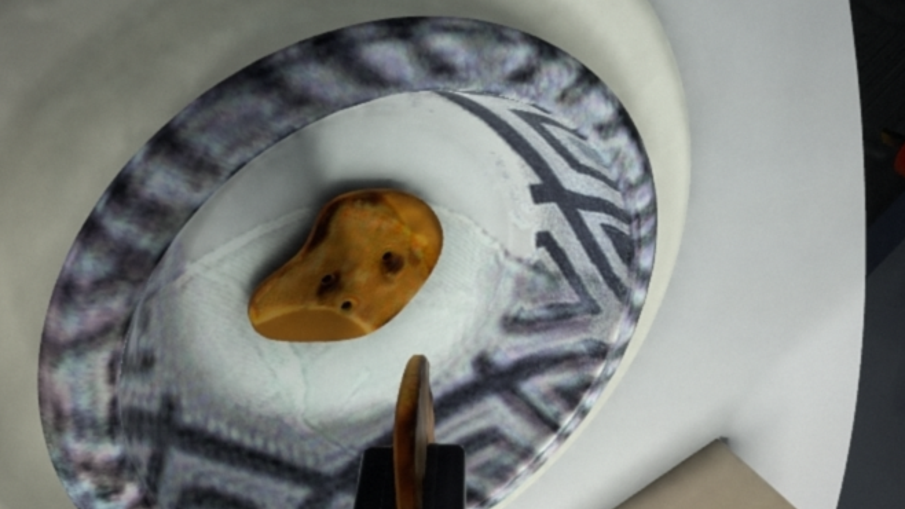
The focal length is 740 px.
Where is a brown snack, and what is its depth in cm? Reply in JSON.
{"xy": [384, 223], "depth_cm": 18.6}
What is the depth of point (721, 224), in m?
0.273
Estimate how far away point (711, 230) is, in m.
0.272
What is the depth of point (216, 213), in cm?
17.0
